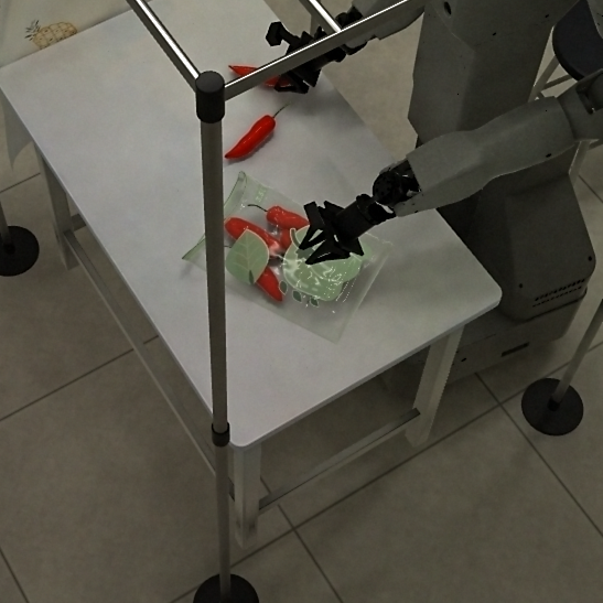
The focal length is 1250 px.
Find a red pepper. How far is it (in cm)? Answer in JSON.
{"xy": [262, 127], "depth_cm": 252.2}
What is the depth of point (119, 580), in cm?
283.7
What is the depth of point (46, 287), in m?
3.229
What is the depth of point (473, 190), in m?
2.211
